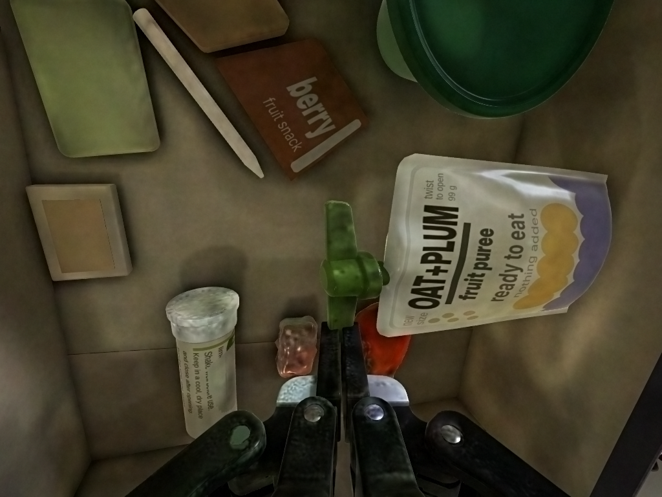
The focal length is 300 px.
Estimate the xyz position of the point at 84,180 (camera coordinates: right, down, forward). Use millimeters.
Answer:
(-114, -31, 141)

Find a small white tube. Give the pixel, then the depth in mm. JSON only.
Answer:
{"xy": [211, 327], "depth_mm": 145}

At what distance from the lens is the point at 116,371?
0.17m

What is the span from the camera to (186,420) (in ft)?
0.56

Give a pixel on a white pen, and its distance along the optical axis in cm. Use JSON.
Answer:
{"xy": [183, 76], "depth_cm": 13.2}

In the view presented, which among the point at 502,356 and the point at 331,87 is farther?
the point at 502,356

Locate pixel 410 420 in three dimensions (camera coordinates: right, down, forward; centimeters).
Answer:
(2.2, 4.8, 8.5)

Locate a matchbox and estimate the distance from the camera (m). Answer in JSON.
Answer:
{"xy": [90, 228], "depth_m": 0.139}

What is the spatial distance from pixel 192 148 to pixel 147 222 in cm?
4.4

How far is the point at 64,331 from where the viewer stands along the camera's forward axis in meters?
0.16

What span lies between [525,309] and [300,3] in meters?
0.17

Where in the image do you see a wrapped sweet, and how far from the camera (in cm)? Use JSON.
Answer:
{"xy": [295, 360], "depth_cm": 17.9}

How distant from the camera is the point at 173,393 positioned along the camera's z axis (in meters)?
0.19

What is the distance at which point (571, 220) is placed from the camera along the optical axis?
116 millimetres

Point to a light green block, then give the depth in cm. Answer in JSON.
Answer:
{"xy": [106, 76], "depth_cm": 12.3}

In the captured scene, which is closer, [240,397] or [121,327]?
[121,327]

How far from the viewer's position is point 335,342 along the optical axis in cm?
11.1

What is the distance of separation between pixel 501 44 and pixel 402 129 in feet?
0.23

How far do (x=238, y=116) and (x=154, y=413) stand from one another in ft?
0.60

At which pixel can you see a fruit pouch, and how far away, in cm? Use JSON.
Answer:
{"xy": [522, 240], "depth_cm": 11.0}

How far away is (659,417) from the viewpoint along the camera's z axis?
0.13 metres

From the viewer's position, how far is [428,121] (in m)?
0.18

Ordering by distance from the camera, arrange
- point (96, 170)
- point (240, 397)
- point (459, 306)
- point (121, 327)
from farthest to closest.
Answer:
point (240, 397) → point (121, 327) → point (96, 170) → point (459, 306)
